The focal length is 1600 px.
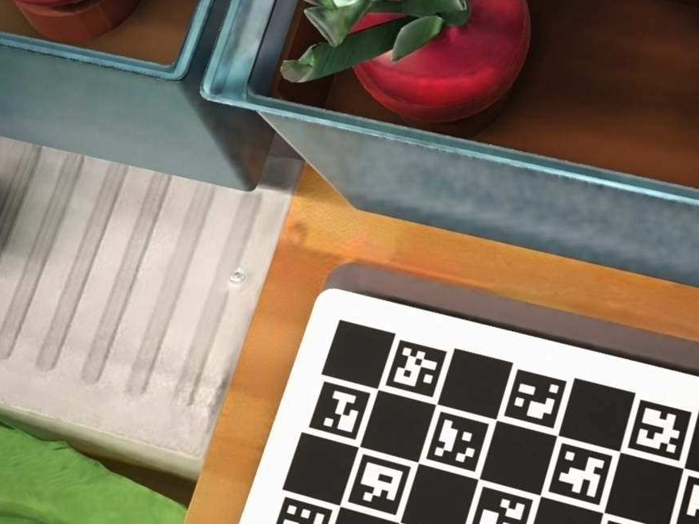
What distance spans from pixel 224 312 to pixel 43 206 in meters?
0.086

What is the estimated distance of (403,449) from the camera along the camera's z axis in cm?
51.1

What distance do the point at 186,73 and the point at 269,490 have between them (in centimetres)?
14.4

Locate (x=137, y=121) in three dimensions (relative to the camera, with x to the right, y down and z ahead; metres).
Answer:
(-0.065, -0.043, 0.496)

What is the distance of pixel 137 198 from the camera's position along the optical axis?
0.605 metres

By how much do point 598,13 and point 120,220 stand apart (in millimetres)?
213

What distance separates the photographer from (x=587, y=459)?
1.639ft

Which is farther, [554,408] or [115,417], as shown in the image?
[115,417]

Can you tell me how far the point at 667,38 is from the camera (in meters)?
0.469

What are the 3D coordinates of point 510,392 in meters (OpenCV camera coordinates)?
(0.051, 0.042, 0.512)

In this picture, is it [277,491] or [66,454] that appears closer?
[277,491]

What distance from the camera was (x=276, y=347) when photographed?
0.574 m

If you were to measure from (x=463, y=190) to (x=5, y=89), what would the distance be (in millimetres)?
150

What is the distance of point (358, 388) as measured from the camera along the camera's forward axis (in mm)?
521

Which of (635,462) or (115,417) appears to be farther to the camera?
(115,417)

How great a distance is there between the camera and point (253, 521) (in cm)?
51.0

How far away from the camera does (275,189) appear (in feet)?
1.955

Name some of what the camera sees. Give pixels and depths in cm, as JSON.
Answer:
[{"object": "red radish", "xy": [436, 18], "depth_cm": 35.4}]
